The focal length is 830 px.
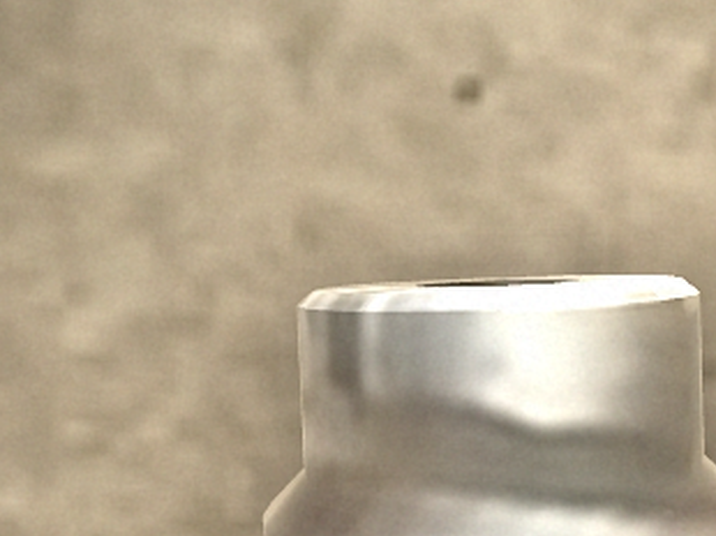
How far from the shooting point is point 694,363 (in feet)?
0.314

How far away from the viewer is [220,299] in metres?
0.146

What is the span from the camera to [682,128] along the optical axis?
5.09 inches

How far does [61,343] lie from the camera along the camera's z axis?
5.95 inches

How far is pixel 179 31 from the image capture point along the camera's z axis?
14.2 cm

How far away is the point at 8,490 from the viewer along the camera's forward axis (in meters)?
0.156

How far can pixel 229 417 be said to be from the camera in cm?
14.8

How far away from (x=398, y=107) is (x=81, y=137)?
0.052 meters

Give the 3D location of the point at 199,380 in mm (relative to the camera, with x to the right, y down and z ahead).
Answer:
(-26, 19, 148)

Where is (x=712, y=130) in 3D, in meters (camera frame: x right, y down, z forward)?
(0.058, -0.023, 0.129)

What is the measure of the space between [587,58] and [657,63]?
0.037 feet

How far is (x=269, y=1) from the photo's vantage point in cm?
13.9

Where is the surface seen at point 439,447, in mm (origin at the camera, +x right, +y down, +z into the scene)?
(9, 19, 89)

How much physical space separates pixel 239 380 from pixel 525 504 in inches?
2.81

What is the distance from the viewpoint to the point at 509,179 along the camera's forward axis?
13.5cm
